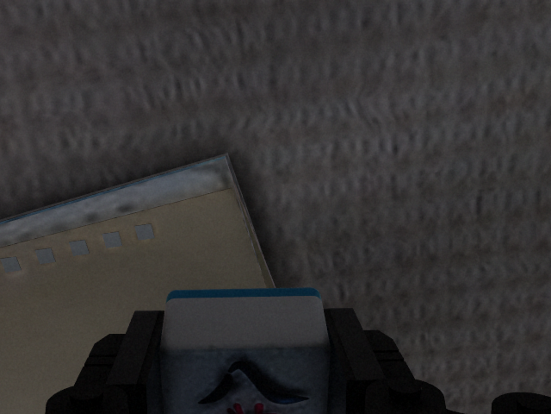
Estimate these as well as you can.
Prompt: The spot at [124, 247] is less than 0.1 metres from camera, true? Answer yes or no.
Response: No.

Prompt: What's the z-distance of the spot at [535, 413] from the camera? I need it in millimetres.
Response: 107 millimetres.

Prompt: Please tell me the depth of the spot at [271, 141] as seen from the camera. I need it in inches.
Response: 8 inches.

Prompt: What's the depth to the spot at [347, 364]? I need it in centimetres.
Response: 13 centimetres.

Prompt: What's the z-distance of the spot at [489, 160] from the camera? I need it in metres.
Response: 0.20 metres.

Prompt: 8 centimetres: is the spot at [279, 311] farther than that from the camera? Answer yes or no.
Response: Yes.

